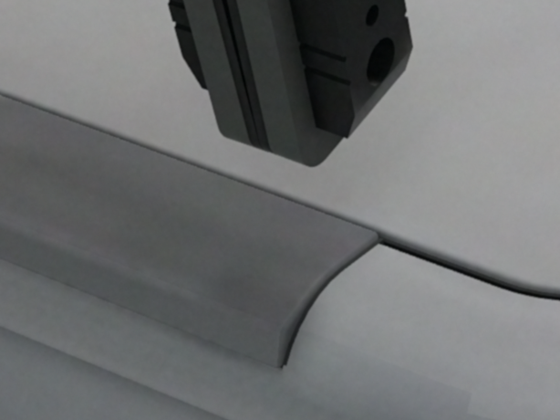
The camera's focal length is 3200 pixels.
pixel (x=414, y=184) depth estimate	47 cm
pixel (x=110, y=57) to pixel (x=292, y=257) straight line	7 cm
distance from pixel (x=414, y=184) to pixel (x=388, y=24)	6 cm
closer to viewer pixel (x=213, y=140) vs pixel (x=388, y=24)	pixel (x=388, y=24)
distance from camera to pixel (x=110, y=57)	50 cm
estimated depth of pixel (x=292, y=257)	45 cm
